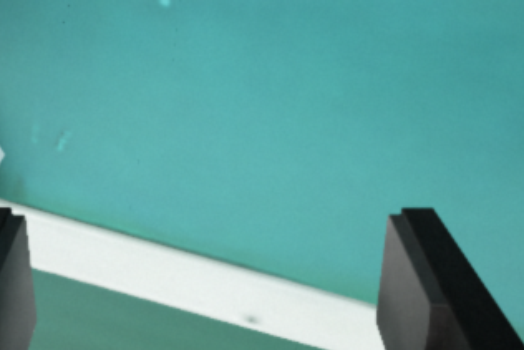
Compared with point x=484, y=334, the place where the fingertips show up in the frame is higher.
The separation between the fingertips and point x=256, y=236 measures 7.2 in.
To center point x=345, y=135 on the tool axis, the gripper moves 2.2 in to the right and 1.0 in down.
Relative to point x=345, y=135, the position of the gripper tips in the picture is lower.
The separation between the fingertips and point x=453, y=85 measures 6.4 in.
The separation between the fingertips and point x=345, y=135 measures 6.3 in.
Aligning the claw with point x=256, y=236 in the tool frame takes 0.9 in to the right and 3.1 in down.
